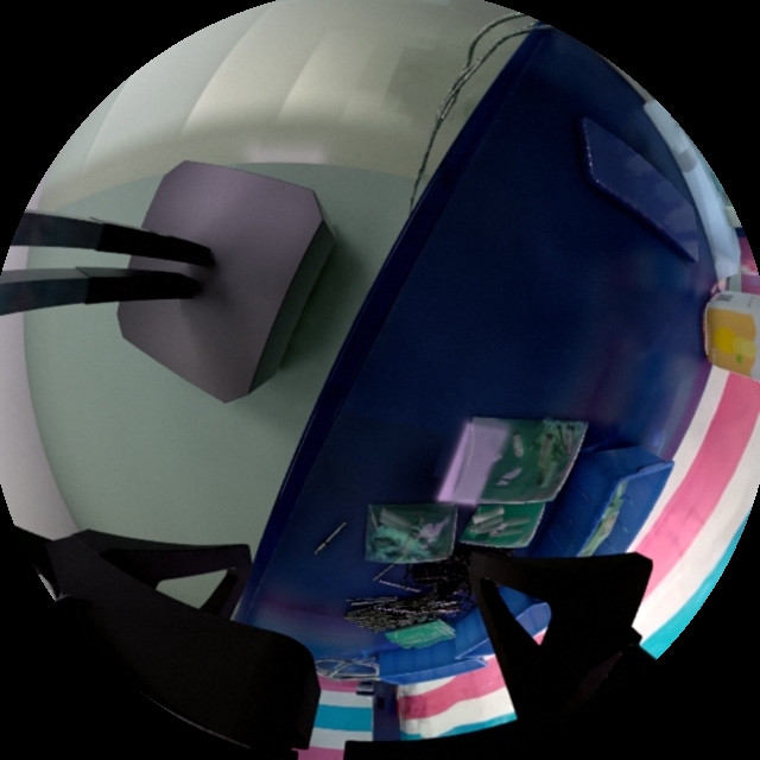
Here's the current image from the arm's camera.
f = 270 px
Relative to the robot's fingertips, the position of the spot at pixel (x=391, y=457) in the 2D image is higher.
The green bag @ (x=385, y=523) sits 7.0 cm from the gripper's fingertips.
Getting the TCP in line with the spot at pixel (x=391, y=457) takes 1.6 cm right and 4.1 cm up.
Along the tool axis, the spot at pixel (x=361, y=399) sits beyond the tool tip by 4.5 cm.
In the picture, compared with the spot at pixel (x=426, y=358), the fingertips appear lower.
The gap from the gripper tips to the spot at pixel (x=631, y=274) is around 25.3 cm.
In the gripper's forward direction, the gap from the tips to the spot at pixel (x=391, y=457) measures 5.9 cm.
